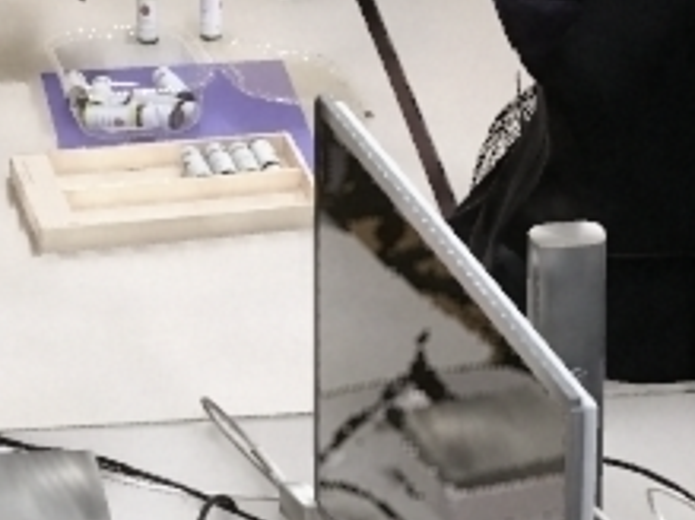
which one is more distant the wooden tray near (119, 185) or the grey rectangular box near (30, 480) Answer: The wooden tray.
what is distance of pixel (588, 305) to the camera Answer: Roughly 3.57 m.
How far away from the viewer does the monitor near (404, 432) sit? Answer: Roughly 3.60 m.
